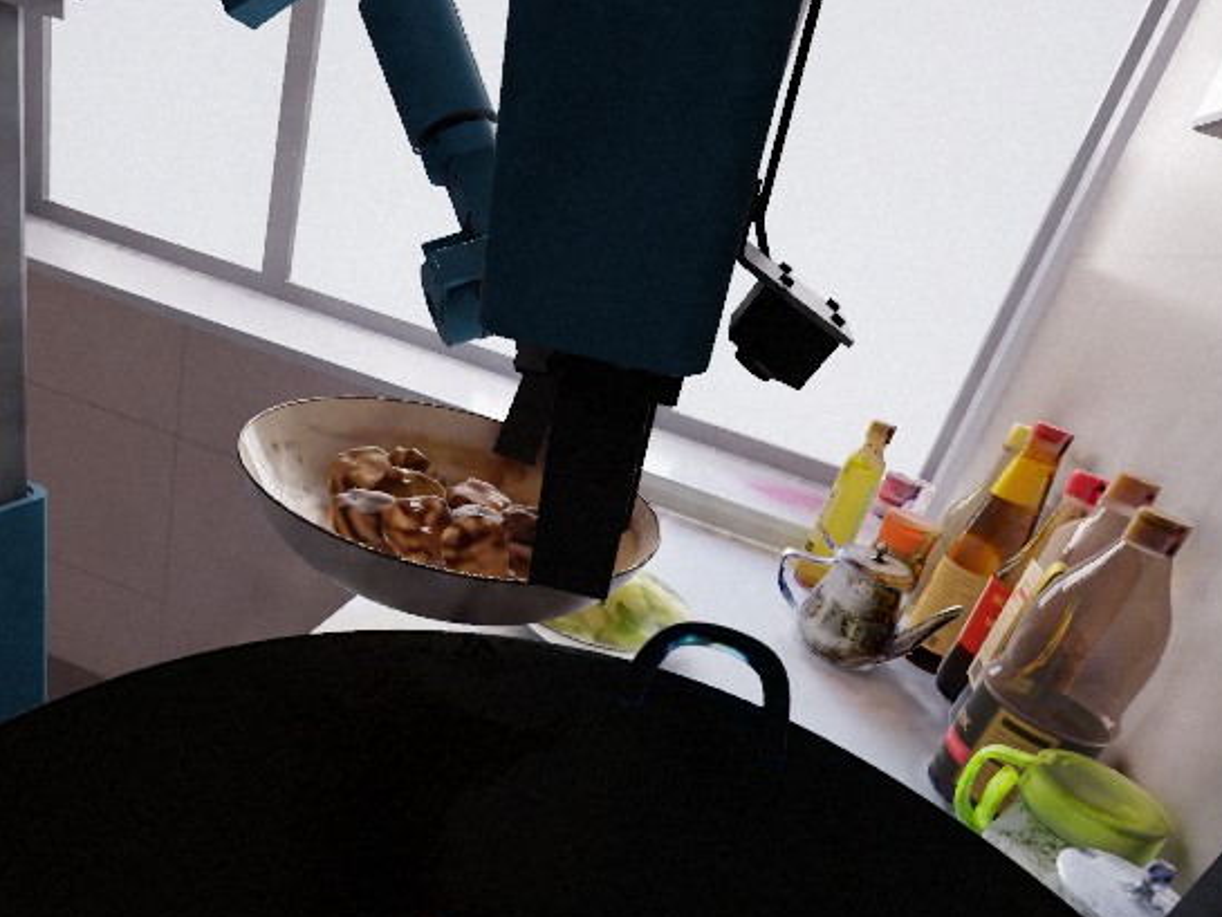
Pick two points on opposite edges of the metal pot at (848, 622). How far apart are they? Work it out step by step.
Real size ≈ 15.2 cm
Edge pixels: (795, 549), (912, 652)
Size in the image = sqrt((912 - 795)^2 + (652 - 549)^2) = 156 px
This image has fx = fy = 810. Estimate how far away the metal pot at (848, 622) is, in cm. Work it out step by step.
Depth = focal length * real size / size in the image = 810 * 15.2 / 156 = 78.9 cm
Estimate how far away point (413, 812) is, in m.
0.317
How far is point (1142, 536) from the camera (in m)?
0.560
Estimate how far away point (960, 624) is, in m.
0.840
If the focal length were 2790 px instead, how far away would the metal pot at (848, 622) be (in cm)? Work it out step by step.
Depth = focal length * real size / size in the image = 2790 * 15.2 / 156 = 271.8 cm
